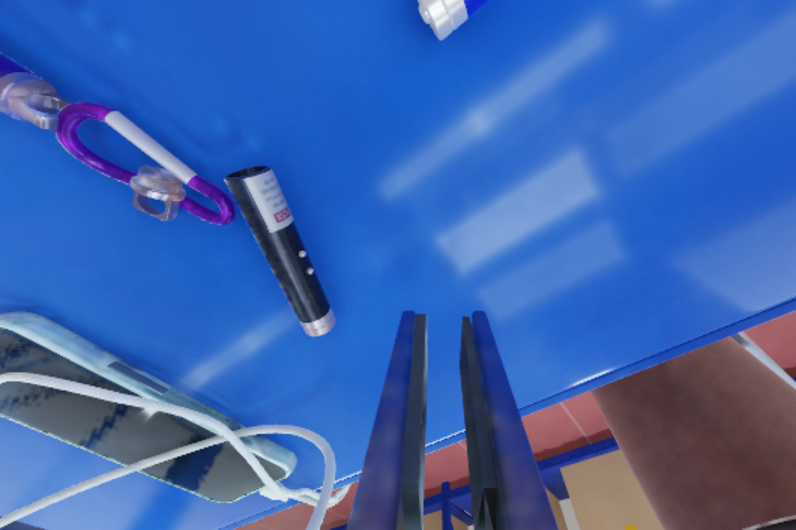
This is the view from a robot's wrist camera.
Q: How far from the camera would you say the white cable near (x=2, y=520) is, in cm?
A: 12.1cm.
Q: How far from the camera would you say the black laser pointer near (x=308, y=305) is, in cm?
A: 10.5cm.
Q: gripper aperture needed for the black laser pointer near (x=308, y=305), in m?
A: 0.013m.
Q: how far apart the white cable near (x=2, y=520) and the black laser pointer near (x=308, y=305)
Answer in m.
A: 0.165m.
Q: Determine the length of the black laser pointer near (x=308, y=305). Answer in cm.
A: 6.3cm.
